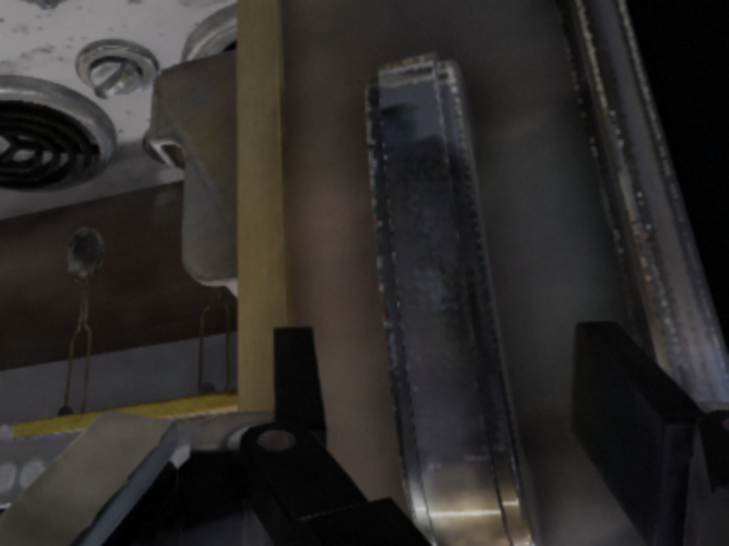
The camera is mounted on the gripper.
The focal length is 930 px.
How far are the fingers' ends from the spot at pixel (328, 198)? Give it in centimetres. Number only. Answer: 6.5
What is the lateral distance, with direction, from the gripper tips to the spot at pixel (534, 439)? Give it in centimetres. Answer: right by 2.1
Project the fingertip-to-spot at pixel (534, 439) vector onto the approach axis: how long is it? Give it in centimetres. Number only. Answer: 0.9
From the gripper's perspective, how far above or below its aim is the spot at pixel (534, 439)? Give it in centimetres. Answer: down by 2.1
